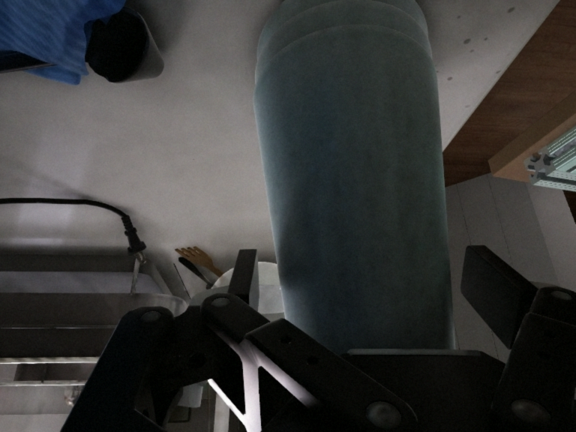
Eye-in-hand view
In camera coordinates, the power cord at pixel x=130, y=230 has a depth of 37.3 centimeters.
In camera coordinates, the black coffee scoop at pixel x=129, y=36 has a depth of 19.5 centimeters.
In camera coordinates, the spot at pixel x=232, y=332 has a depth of 9.8 centimeters.
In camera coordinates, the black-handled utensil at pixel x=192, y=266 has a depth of 49.5 centimeters.
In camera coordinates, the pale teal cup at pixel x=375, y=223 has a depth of 13.0 centimeters.
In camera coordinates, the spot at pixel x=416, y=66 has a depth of 15.9 centimeters.
